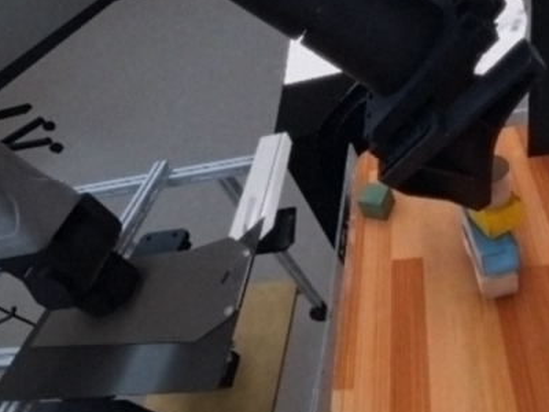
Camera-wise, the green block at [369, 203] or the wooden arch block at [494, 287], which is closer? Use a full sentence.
The nearer to the camera, of the green block at [369, 203] and the wooden arch block at [494, 287], is the wooden arch block.

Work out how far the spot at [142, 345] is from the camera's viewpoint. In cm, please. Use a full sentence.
The camera sees the spot at [142, 345] at a depth of 42.2 centimeters.

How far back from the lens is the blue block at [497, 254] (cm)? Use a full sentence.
The distance from the camera to the blue block at [497, 254] is 26.8 centimeters.

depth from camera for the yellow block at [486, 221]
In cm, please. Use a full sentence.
The z-distance from the camera to the yellow block at [486, 221] is 26.5 centimeters.

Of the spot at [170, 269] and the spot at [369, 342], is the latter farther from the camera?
no

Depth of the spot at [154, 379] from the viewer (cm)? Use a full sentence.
Looking through the camera, the spot at [154, 379] is about 38.9 centimeters away.

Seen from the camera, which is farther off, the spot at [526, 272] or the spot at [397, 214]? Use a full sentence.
Of the two, the spot at [526, 272] and the spot at [397, 214], the farther is the spot at [397, 214].

